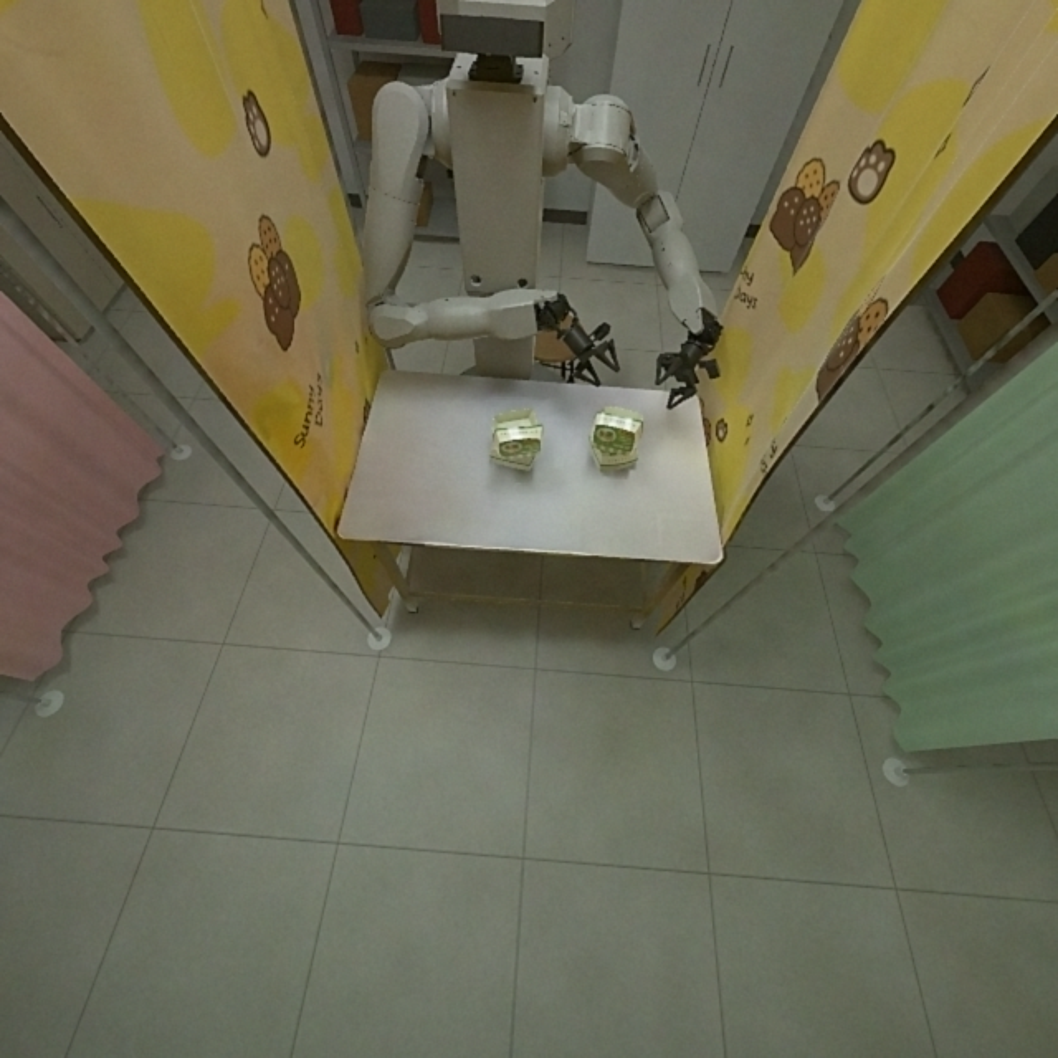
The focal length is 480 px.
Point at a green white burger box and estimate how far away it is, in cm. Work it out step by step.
Location: (523, 432)
Edges: (492, 436), (543, 430)
Size in the image = sqrt((543 - 492)^2 + (436 - 430)^2) = 51 px
Real size: about 12.4 cm
Distance = focal length * real size / size in the image = 480 * 12.4 / 51 = 116.7 cm
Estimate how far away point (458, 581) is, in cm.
198.1
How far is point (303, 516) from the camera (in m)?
2.101
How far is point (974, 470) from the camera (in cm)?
148.6
